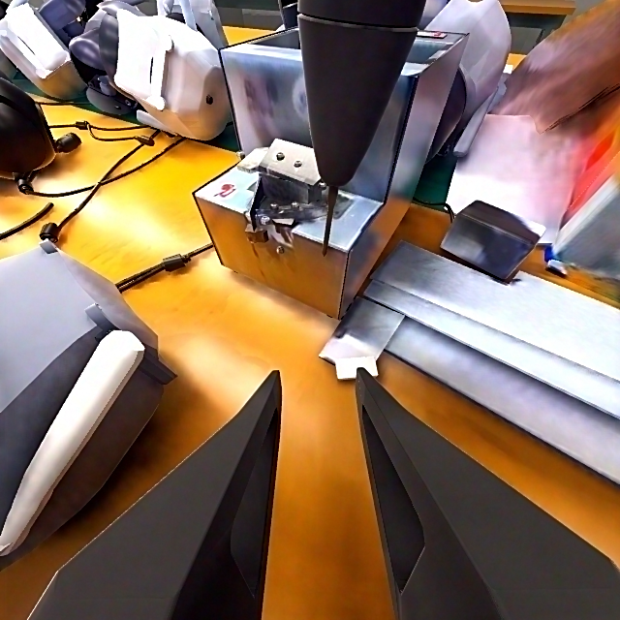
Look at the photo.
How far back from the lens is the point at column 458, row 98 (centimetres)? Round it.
28 centimetres

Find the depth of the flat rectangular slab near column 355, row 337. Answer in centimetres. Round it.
19 centimetres

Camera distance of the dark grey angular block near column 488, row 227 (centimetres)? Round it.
21 centimetres

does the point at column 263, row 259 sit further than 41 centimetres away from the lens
no

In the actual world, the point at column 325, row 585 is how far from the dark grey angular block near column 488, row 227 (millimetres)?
266 millimetres

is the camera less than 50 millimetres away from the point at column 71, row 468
no

